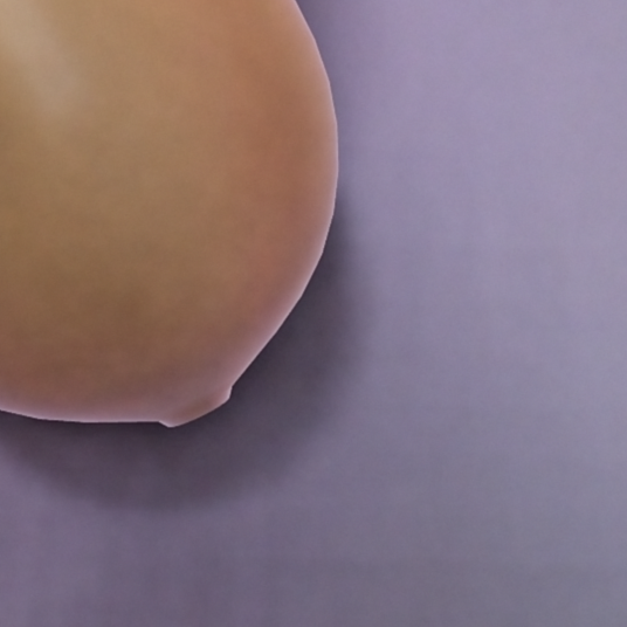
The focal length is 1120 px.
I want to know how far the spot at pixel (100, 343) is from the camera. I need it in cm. The depth is 7.5cm.
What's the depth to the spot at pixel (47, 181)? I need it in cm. It's roughly 6.9cm from the lens.
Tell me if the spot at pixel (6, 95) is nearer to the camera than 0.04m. No
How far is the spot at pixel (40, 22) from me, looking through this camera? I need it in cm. That's 6.8cm.
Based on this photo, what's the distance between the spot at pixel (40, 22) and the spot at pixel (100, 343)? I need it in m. They're about 0.022m apart.
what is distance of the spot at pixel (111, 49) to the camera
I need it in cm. Somewhere near 6.9cm.
